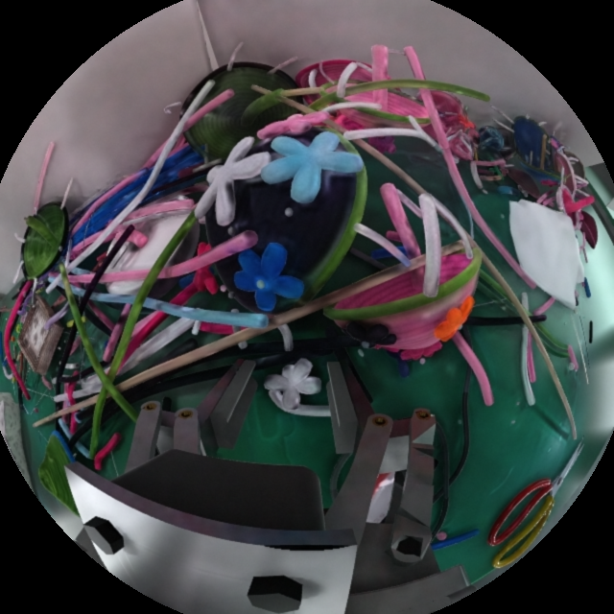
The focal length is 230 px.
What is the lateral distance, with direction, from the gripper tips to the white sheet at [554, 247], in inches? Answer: 14.3 in right
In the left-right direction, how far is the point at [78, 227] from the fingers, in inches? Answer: 11.0 in left
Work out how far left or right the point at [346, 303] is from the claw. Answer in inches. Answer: 1.4 in right
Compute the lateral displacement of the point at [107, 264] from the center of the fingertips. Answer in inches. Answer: 6.8 in left
